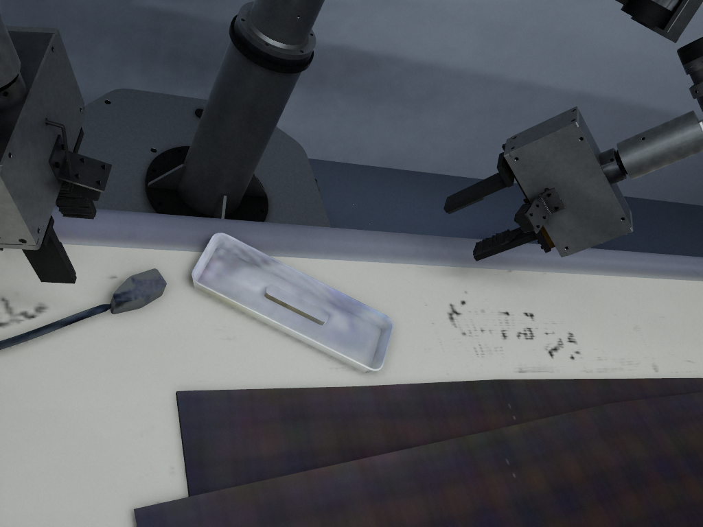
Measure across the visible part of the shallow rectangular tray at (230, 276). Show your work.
Actual size: about 22.8 cm
Edges: (201, 256), (387, 349)
Apparent size = sqrt((387 - 201)^2 + (349 - 256)^2) = 208 px
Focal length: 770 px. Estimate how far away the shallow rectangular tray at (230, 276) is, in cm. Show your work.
Depth = focal length * actual size / apparent size = 770 * 22.8 / 208 = 84.4 cm
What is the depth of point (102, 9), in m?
1.70
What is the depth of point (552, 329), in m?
1.02
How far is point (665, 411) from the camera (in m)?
1.00
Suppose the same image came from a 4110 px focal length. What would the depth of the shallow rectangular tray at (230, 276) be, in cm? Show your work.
Depth = focal length * actual size / apparent size = 4110 * 22.8 / 208 = 450.5 cm
